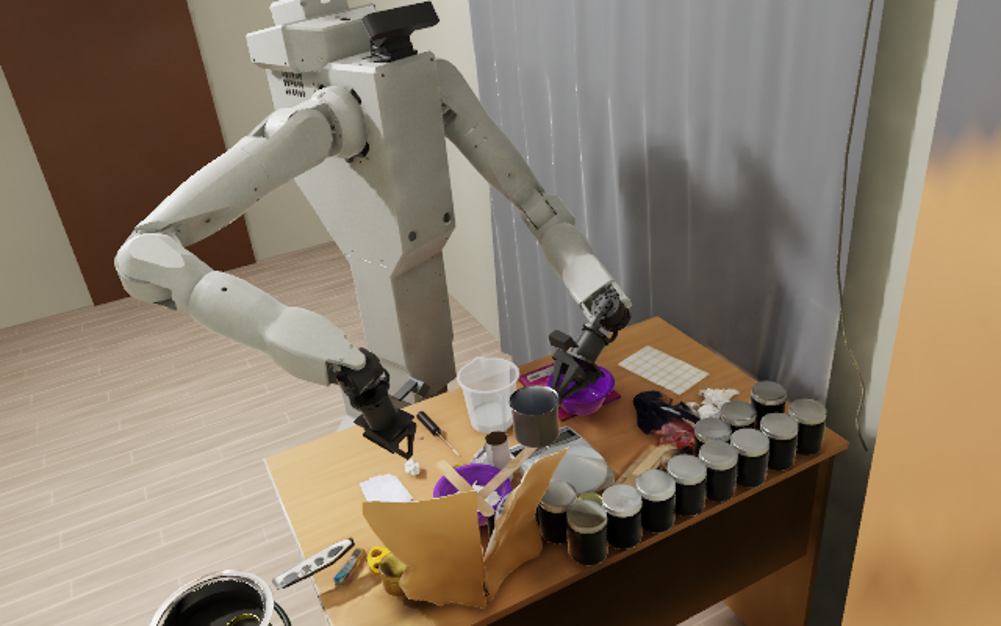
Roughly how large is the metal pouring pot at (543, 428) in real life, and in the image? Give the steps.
Actual size: about 12.6 cm
Edge pixels: (534, 384), (534, 447)
Size in pixels = 447 - 384 = 63 px
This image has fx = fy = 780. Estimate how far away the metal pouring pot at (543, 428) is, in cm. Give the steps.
Distance = focal length * actual size / size in pixels = 780 * 12.6 / 63 = 156.0 cm
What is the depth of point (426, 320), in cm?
201.6
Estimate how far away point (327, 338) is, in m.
1.332
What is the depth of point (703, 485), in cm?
150.3
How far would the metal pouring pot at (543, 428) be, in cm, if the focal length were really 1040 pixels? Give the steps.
Distance = focal length * actual size / size in pixels = 1040 * 12.6 / 63 = 208.0 cm
